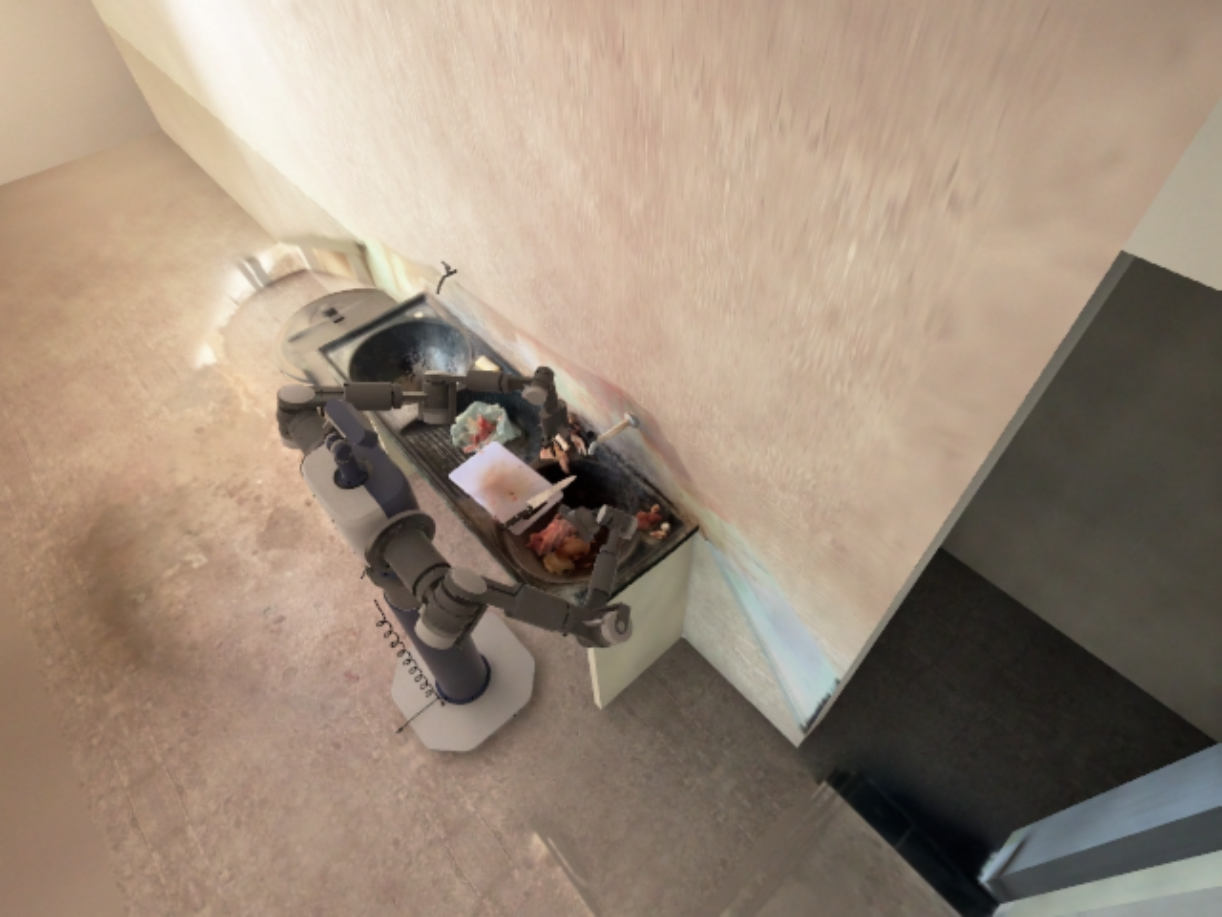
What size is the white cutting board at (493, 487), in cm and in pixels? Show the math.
Real span ≈ 20.6 cm
Edge pixels: (479, 504), (519, 458)
Apparent span = √((519 − 479)² + (504 − 458)²) = 61 px
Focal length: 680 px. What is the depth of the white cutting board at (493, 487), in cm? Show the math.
Distance = focal length × real span ÷ apparent span = 680 × 20.6 ÷ 61 = 229.6 cm
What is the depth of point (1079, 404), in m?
2.117
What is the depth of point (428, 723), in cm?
249.8
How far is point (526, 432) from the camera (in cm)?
245.8
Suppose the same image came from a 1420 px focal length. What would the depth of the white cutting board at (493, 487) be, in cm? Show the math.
Distance = focal length × real span ÷ apparent span = 1420 × 20.6 ÷ 61 = 479.5 cm
